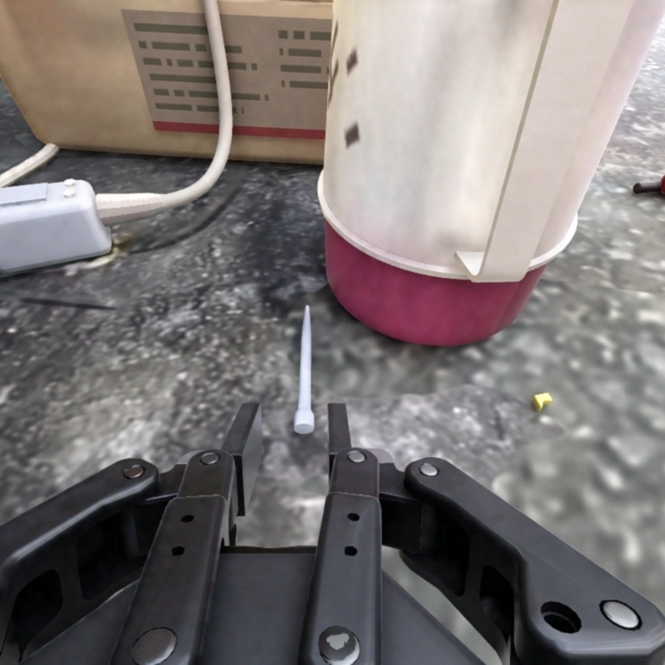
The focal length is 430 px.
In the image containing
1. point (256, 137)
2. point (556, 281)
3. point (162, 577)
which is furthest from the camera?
point (256, 137)

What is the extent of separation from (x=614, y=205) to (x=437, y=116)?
0.943 feet

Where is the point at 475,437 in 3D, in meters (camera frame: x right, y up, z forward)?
(0.073, -0.054, 0.220)

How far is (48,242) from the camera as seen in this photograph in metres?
0.281

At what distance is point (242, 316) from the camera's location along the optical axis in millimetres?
271

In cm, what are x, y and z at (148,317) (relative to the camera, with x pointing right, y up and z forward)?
(-11.5, 0.9, 26.8)

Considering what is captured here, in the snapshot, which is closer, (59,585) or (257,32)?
(59,585)

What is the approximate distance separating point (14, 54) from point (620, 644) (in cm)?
47.5

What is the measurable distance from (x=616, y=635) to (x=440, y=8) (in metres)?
0.169

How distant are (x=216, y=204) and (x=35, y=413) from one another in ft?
0.668

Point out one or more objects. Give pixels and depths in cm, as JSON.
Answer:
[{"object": "thin white tapered rod", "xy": [305, 414], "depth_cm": 21.5}]

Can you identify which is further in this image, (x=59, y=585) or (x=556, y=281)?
(x=556, y=281)

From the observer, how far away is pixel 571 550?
0.084 m

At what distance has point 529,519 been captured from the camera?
0.092 m

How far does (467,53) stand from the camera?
14.5cm

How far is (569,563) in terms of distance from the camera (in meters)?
0.081

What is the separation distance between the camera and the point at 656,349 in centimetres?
26.2

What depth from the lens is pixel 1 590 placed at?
2.95 inches
